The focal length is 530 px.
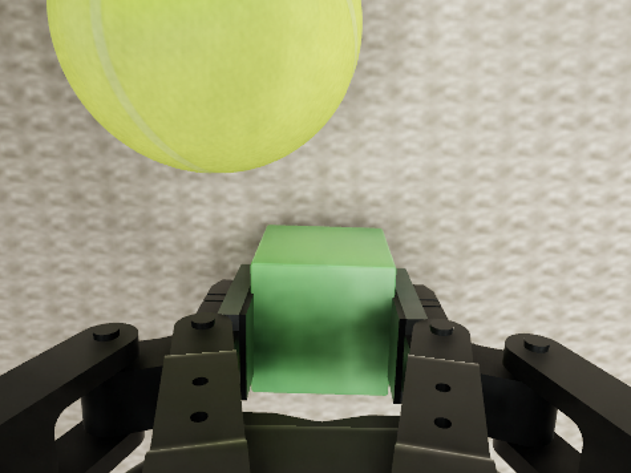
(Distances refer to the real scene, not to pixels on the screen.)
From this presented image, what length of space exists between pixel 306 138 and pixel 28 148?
0.317ft

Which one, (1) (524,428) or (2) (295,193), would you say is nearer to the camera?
(1) (524,428)

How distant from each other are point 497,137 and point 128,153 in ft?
0.370

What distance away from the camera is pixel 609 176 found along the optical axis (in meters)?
0.160

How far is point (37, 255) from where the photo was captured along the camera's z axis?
173mm

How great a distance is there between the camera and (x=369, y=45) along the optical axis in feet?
0.494

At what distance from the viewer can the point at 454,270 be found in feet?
0.560

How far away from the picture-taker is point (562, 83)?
15.2cm

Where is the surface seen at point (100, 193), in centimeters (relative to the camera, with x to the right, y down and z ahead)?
(-6.7, -1.4, 16.6)

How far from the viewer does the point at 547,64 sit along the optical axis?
151 millimetres

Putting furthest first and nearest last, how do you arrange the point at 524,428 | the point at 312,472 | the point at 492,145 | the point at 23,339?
the point at 23,339
the point at 492,145
the point at 524,428
the point at 312,472

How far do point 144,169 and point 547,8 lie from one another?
128 mm

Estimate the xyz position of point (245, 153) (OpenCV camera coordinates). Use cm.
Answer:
(-1.4, -1.7, 10.8)

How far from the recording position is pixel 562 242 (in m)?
0.167

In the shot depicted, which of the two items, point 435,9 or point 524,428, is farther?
point 435,9

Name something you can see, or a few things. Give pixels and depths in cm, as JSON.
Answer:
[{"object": "green cube", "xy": [338, 310], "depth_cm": 13.3}]

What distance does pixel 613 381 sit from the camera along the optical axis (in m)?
0.095
